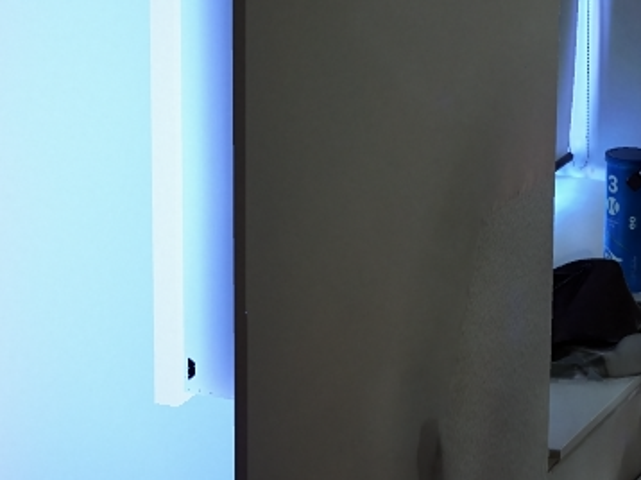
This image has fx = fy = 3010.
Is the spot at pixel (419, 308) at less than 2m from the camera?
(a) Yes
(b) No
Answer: (b)
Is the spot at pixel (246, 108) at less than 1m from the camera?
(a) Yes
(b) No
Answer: (b)
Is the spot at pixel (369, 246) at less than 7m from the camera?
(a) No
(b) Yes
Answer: (b)
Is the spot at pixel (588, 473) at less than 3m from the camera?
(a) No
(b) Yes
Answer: (a)
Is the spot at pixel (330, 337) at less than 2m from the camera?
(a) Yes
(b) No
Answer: (b)
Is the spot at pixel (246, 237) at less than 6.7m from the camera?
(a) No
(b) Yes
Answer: (b)
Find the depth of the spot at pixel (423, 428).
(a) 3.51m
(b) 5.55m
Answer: (a)
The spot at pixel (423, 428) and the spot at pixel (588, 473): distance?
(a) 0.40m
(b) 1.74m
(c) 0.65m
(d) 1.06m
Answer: (c)
